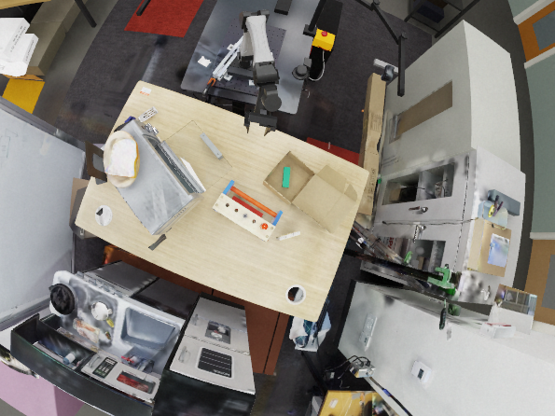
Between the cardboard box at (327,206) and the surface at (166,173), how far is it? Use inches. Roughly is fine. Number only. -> 25
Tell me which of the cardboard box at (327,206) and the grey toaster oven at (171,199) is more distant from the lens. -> cardboard box
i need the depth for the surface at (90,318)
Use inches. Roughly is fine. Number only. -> 39
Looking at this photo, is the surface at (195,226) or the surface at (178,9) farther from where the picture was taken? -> surface at (178,9)
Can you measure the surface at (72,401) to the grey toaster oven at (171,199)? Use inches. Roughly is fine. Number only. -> 54
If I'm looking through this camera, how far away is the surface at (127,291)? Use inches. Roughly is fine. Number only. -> 47
